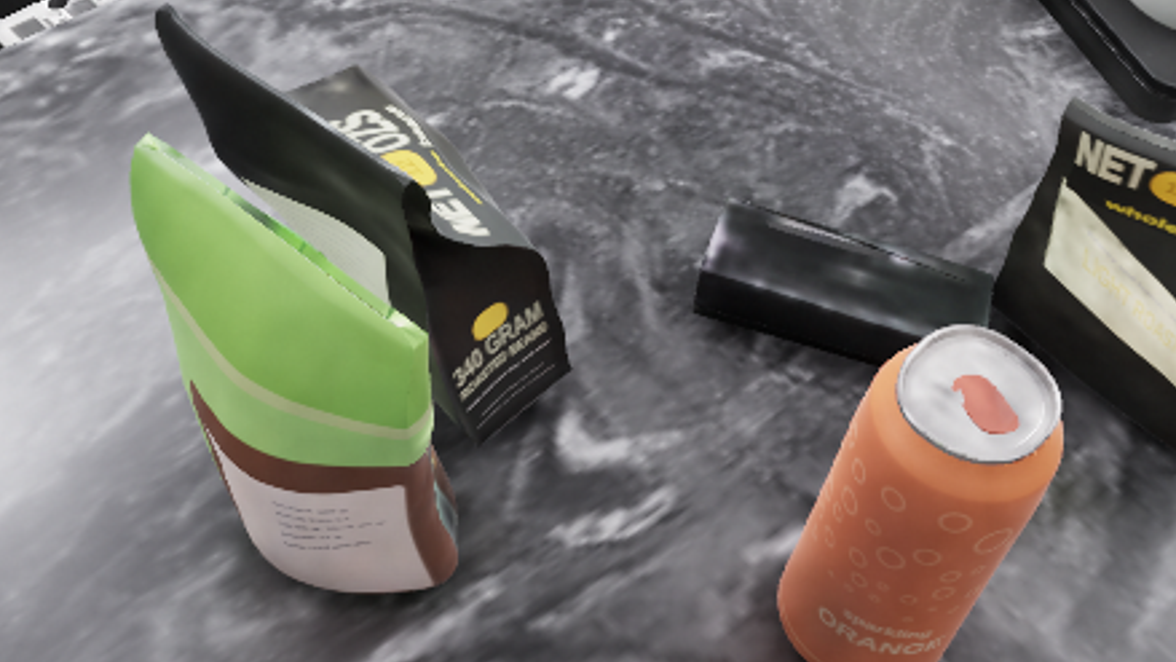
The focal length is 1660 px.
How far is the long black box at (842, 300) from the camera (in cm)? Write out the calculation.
Real span ≈ 5.5 cm
Edge pixels: (828, 353), (861, 235)
Span in pixels = √((861 - 828)² + (353 - 235)²) = 123 px
Depth = focal length · real span / span in pixels = 1660 · 5.5 / 123 = 74.2 cm
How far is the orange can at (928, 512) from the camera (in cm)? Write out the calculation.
Real span ≈ 6.3 cm
Edge pixels: (833, 465), (1007, 552)
Span in pixels = √((1007 - 833)² + (552 - 465)²) = 195 px
Depth = focal length · real span / span in pixels = 1660 · 6.3 / 195 = 53.6 cm
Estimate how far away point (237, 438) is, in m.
0.542
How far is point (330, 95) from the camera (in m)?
0.630
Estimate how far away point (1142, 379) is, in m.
0.701
